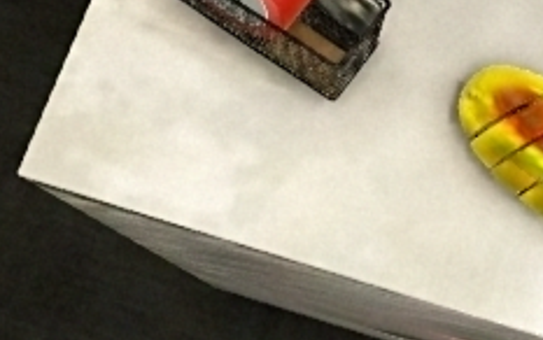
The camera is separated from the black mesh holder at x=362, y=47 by 0.44 meters.
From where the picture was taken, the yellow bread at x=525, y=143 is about 0.43 meters away.
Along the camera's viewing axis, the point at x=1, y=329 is 1.50 meters out.
